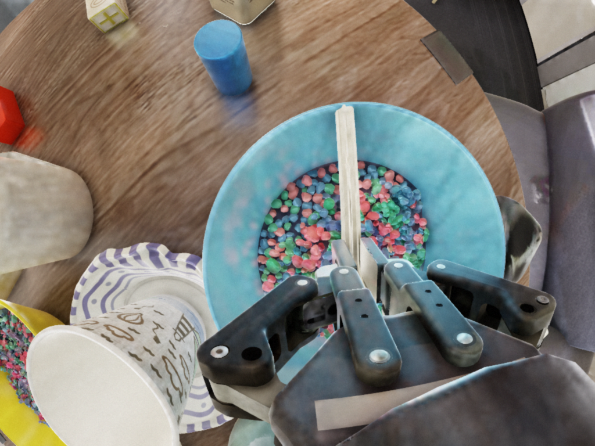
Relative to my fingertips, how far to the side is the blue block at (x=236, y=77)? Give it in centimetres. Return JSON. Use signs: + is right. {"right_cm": -6.9}
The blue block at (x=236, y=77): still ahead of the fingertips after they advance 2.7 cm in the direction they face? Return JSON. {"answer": true}
